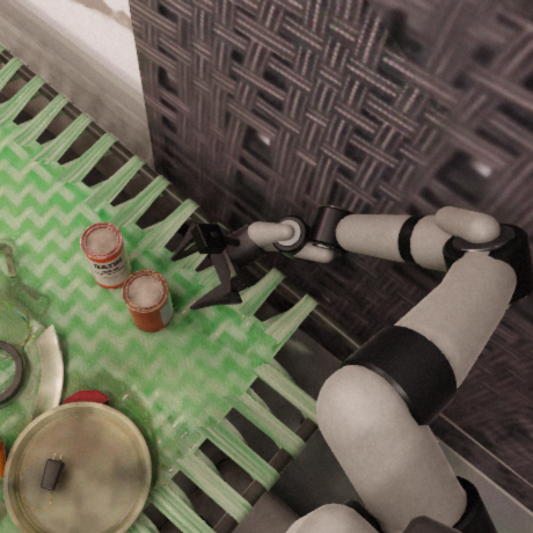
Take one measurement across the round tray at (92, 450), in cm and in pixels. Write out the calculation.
Actual span ≈ 22.1 cm
Opposite edges: (3, 477), (151, 477)
Apparent span = 151 − 3 = 148 px
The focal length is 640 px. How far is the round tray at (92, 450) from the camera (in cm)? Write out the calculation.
Depth = focal length × actual span ÷ apparent span = 640 × 22.1 ÷ 148 = 95.6 cm
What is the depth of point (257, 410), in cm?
104.6
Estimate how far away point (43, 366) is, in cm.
106.0
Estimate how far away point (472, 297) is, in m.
0.60
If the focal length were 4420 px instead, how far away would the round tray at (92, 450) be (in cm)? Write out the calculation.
Depth = focal length × actual span ÷ apparent span = 4420 × 22.1 ÷ 148 = 660.0 cm
